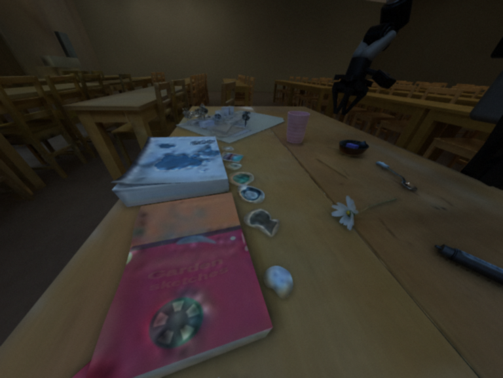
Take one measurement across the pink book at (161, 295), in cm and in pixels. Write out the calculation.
Real size ≈ 20.6 cm
Edge pixels: (137, 215), (184, 368)
Apparent size = √((184 − 137)² + (368 − 215)²) = 160 px
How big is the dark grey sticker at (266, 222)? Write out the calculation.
Real size ≈ 6.4 cm
Edge pixels: (247, 212), (277, 229)
Apparent size = √((277 − 247)² + (229 − 212)²) = 34 px
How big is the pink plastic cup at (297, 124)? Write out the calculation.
Real size ≈ 12.3 cm
Edge pixels: (296, 143), (298, 111)
Apparent size = √((298 − 296)² + (143 − 111)²) = 32 px
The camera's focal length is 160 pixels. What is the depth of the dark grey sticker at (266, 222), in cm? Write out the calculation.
Depth = focal length × real size ÷ apparent size = 160 × 6.4 ÷ 34 = 30.1 cm
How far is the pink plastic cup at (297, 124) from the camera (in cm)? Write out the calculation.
Depth = focal length × real size ÷ apparent size = 160 × 12.3 ÷ 32 = 61.5 cm
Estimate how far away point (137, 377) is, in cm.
12.8
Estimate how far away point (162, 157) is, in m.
0.415
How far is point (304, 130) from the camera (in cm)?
58.8
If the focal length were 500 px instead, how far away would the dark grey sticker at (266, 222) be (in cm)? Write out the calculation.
Depth = focal length × real size ÷ apparent size = 500 × 6.4 ÷ 34 = 94.1 cm
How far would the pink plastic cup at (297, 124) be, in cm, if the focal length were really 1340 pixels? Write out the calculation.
Depth = focal length × real size ÷ apparent size = 1340 × 12.3 ÷ 32 = 515.1 cm
